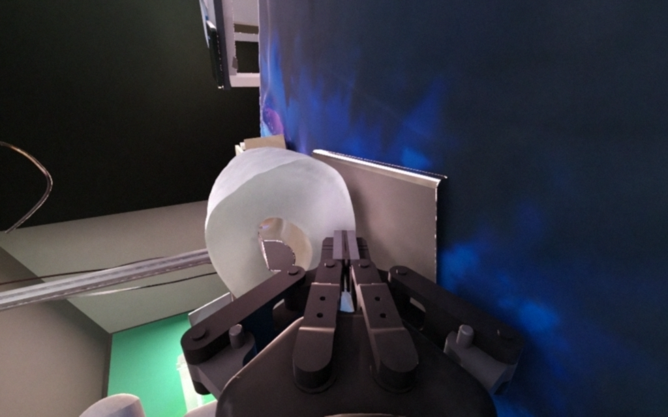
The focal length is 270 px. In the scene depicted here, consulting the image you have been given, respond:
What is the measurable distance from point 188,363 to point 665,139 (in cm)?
15.5

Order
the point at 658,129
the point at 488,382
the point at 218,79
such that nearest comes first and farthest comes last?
the point at 658,129
the point at 488,382
the point at 218,79

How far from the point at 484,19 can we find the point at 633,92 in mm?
56

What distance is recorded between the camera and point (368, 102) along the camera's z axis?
184mm

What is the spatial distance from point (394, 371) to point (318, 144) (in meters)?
0.23

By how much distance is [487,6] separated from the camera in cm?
10.1

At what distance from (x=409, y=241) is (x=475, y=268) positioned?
41 mm

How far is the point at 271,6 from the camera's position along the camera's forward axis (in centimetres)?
33.7

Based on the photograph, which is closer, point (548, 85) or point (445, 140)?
point (548, 85)

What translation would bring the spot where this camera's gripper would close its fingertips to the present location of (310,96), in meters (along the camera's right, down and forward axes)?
(-0.031, -0.139, 0.098)

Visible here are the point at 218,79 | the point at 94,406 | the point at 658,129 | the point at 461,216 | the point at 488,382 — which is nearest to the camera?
the point at 658,129

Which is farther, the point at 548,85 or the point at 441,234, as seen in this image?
the point at 441,234

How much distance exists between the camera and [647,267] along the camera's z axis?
0.245 ft

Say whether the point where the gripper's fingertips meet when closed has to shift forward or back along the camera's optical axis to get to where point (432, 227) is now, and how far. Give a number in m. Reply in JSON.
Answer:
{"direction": "back", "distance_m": 0.038}

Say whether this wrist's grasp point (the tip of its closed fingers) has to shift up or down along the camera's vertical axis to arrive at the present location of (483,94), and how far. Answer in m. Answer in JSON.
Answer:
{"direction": "up", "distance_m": 0.071}

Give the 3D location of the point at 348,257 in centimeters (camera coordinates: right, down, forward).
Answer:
(0.8, 2.6, 14.8)

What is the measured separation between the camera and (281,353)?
0.307 feet

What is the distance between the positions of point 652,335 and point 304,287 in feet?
0.38

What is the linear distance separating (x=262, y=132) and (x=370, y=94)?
0.40m

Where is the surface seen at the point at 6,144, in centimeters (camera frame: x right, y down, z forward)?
(-54.8, -10.6, 45.7)

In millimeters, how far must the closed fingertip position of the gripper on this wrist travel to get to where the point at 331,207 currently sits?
27

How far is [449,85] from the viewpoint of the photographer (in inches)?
4.84

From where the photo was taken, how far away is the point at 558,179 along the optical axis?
3.56 inches

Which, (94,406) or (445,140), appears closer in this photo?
(445,140)

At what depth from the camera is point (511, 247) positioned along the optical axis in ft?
0.36

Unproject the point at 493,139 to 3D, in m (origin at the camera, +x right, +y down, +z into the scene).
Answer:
(0.063, -0.028, 0.108)

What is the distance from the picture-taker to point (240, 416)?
0.248ft
